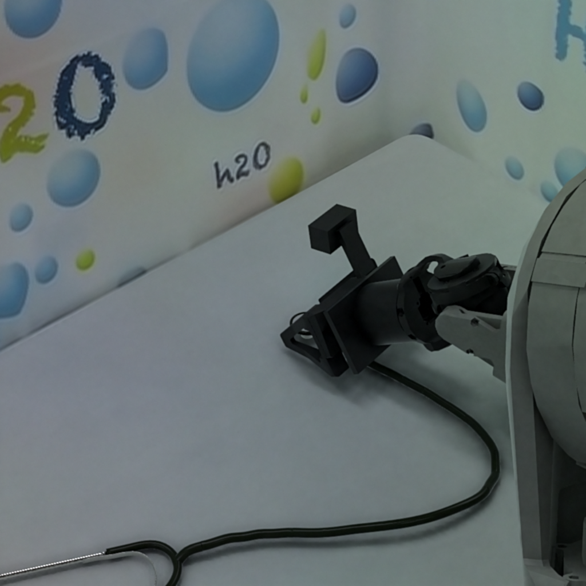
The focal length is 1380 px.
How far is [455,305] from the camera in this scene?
3.726 feet

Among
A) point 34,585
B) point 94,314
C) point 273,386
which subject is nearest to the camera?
point 34,585

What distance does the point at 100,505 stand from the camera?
1.168 meters

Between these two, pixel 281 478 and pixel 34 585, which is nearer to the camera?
pixel 34 585

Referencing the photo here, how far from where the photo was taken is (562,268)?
0.479 metres

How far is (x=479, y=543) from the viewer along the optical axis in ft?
3.690

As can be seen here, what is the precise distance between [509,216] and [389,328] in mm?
334

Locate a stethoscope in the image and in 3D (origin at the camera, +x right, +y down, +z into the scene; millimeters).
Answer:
(96,556), at (-158, 212, 1112)

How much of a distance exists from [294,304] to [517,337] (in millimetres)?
883

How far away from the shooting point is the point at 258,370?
1.298m

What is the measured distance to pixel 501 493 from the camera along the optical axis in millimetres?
1168

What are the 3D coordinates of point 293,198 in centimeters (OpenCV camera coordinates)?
(0.1, -10.4, 152.1)

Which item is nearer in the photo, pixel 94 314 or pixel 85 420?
pixel 85 420

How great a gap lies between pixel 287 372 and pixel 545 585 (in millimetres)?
803

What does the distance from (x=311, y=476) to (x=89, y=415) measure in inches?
8.54

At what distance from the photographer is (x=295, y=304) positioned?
137.5cm

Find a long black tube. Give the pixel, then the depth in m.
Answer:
(186, 553), 1.108 m

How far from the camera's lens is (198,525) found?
45.19 inches

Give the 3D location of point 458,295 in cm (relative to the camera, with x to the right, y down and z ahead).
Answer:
(13.5, 0.2, 112.9)
